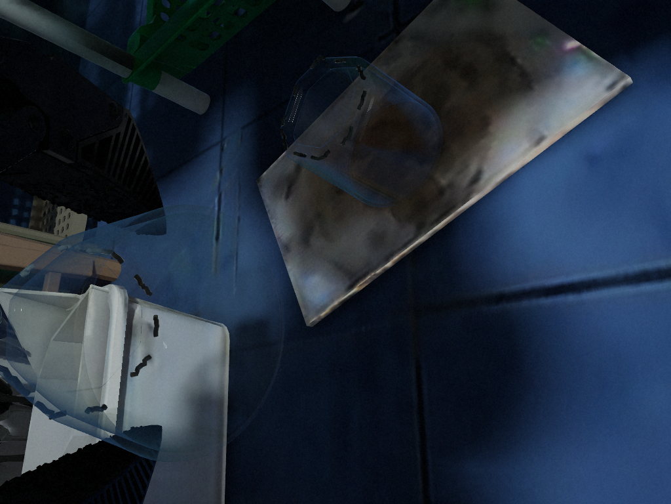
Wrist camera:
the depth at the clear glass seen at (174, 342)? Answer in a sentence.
Its depth is about 204mm.
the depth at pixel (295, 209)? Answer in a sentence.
Its depth is about 375mm.
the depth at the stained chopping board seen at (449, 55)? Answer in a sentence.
Its depth is about 310mm.
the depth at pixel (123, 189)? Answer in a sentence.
Its depth is about 149mm.
